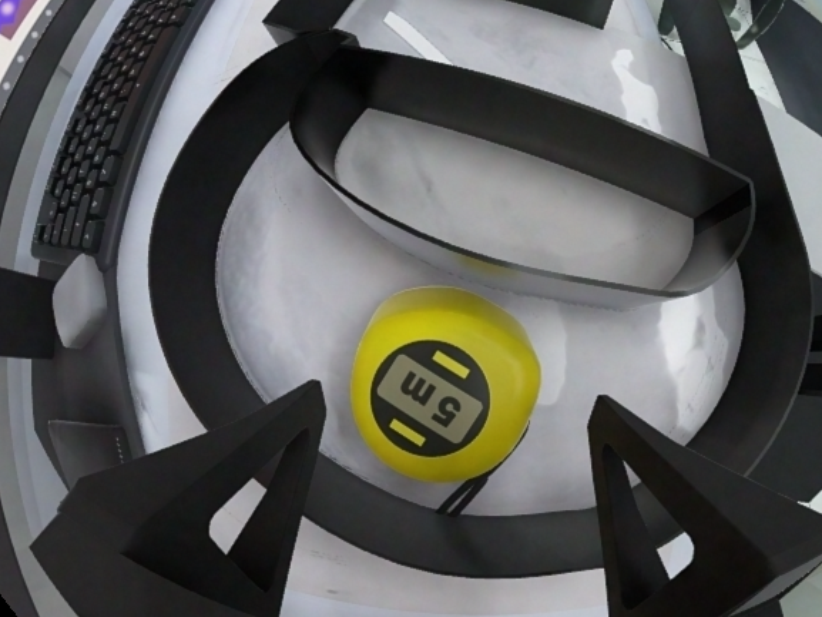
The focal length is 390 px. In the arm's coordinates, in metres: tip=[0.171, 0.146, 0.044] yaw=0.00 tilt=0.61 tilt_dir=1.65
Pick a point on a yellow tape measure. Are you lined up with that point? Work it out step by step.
Yellow tape measure: at (450, 402)
Where the gripper would land if it went straight down: (460, 400)
Error right in the picture: about -0.003 m
Error up in the picture: about -0.001 m
Picture right, in the arm's axes = (cos(yaw), sin(yaw)) = (cos(0.00), sin(0.00)) = (1.000, 0.000)
Picture up, in the arm's axes = (-sin(yaw), cos(yaw)) = (0.000, 1.000)
Move = error right * picture right + error up * picture up = -0.003 * (1.000, 0.000) + (-0.001) * (0.000, 1.000) = (-0.003, -0.001) m
New position = tip + move = (0.171, 0.146) + (-0.003, -0.001) = (0.168, 0.145) m
Distance to move = sqrt((-0.003)^2 + (-0.001)^2) = 0.003 m
Lined up (within 0.02 m)? 0.003 < 0.02, so yes
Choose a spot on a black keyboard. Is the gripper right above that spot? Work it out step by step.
Black keyboard: at (97, 223)
Where the gripper would land if it went straight down: (460, 400)
Error right in the picture: about -0.238 m
Error up in the picture: about 0.067 m
Picture right, in the arm's axes = (cos(yaw), sin(yaw)) = (cos(0.00), sin(0.00)) = (1.000, 0.000)
Picture up, in the arm's axes = (-sin(yaw), cos(yaw)) = (0.000, 1.000)
Move = error right * picture right + error up * picture up = -0.238 * (1.000, 0.000) + 0.067 * (0.000, 1.000) = (-0.238, 0.067) m
New position = tip + move = (0.171, 0.146) + (-0.238, 0.067) = (-0.067, 0.213) m
Distance to move = sqrt((-0.238)^2 + 0.067^2) = 0.247 m
Lined up (within 0.02 m)? 0.247 >= 0.02, so no
